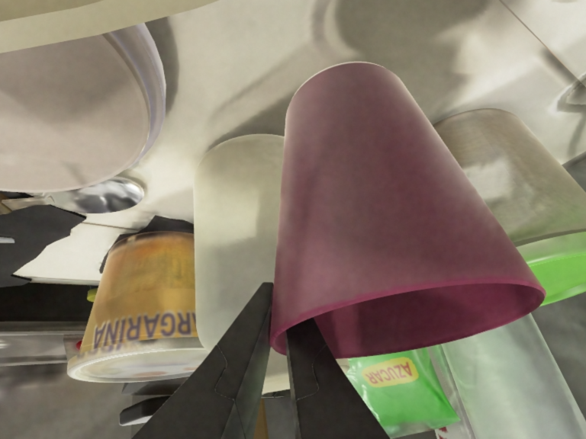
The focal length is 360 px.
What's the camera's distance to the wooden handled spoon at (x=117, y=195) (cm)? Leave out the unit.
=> 27.4
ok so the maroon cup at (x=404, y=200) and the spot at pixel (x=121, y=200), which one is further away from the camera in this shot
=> spot at pixel (x=121, y=200)
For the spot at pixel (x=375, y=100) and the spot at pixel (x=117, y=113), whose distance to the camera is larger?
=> spot at pixel (x=117, y=113)
